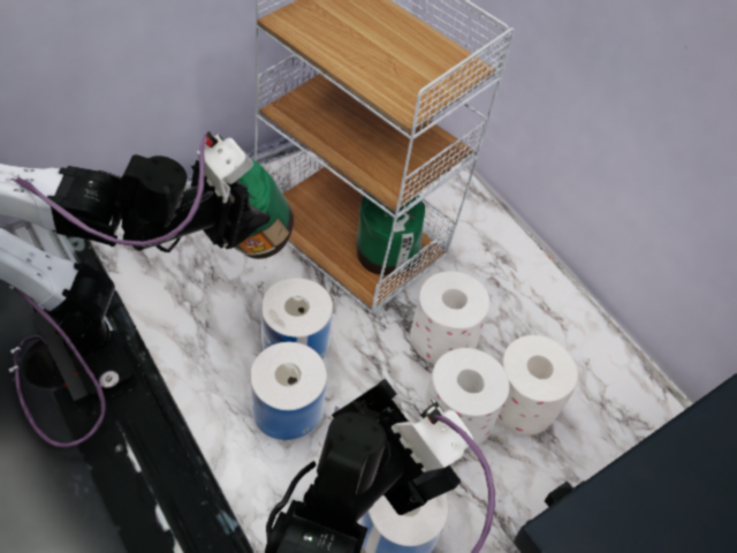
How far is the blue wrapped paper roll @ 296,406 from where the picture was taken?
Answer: Approx. 1.12m
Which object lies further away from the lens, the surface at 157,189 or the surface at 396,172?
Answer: The surface at 396,172
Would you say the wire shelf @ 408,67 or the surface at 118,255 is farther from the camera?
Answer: The surface at 118,255
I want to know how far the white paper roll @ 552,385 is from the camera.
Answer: Approx. 1.17m
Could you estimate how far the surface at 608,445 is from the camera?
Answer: Approx. 1.24m
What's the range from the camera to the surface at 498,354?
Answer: Approx. 1.32m
